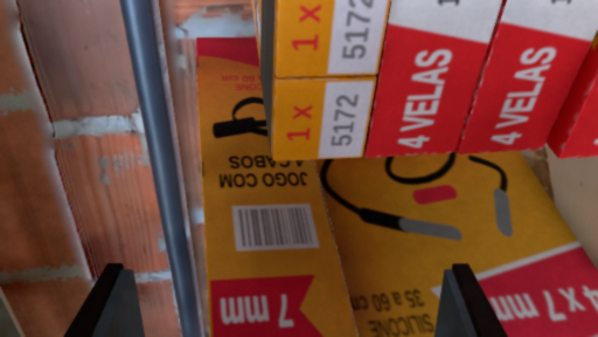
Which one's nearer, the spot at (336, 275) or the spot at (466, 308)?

spot at (466, 308)

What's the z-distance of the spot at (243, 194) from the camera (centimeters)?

24.2

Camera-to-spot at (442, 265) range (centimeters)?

27.4

